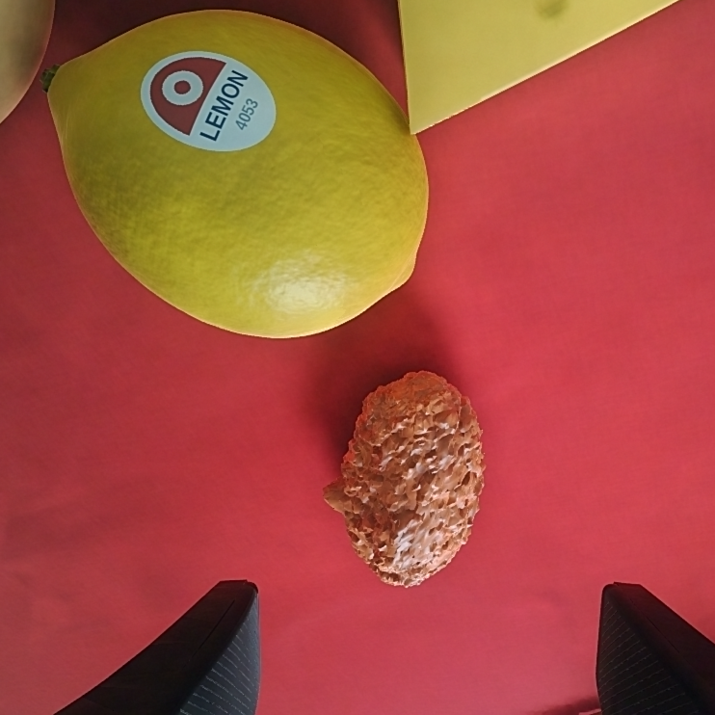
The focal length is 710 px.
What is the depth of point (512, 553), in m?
0.23
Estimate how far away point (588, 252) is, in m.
0.16
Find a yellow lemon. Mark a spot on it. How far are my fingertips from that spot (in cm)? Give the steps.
Where the fingertips would meet: pixel (429, 632), depth: about 12.1 cm
Yellow lemon: pixel (207, 104), depth: about 10.2 cm
Forward = object depth - fingertip depth = 10.2 - 12.1 = -1.9 cm
Right of the fingertips: about -3.3 cm
Down from the fingertips: about -8.4 cm
Total distance = sqrt(forward^2 + right^2 + down^2) = sqrt((-1.9)^2 + (-3.3)^2 + (-8.4)^2) = 9.2 cm
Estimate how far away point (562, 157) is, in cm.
15.2
